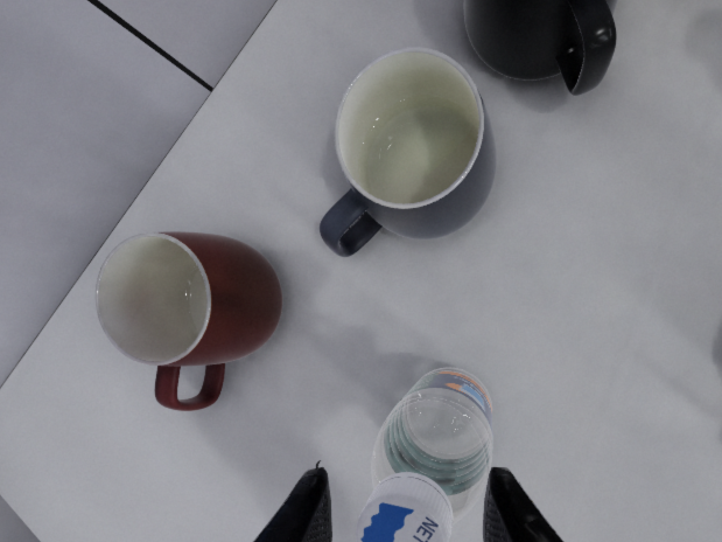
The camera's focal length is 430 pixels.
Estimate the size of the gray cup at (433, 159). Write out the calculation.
Real span ≈ 9.2 cm
Edge pixels: (335, 145), (496, 169)
Span in pixels = √((496 - 335)² + (169 - 145)²) = 163 px
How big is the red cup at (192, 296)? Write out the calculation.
Real span ≈ 10.2 cm
Edge pixels: (130, 359), (246, 243)
Span in pixels = √((246 - 130)² + (359 - 243)²) = 164 px
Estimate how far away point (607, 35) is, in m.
0.207
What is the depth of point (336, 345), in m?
0.324
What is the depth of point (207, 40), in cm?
29.7
